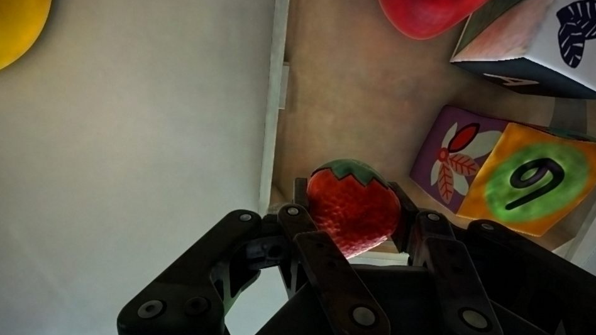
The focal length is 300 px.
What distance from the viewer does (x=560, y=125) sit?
0.245 m

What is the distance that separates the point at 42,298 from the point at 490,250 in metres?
0.452

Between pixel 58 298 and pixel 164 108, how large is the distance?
0.271m

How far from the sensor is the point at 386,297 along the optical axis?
8.1cm

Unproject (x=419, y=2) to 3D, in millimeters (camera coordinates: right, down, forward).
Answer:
(74, -101, 180)

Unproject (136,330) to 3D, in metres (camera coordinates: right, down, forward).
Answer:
(-0.035, 0.036, 0.065)

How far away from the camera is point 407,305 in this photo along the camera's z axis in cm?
7.8

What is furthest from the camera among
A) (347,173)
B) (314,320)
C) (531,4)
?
(531,4)

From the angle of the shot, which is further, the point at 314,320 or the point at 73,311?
the point at 73,311

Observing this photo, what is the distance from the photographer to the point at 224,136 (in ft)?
0.916

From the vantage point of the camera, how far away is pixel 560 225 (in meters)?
0.287

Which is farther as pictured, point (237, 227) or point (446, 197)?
point (446, 197)

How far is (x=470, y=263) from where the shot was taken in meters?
0.086

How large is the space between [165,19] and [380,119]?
201 mm

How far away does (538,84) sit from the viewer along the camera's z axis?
0.701 ft

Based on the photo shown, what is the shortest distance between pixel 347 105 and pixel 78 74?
0.770ft

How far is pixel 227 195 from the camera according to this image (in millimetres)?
302
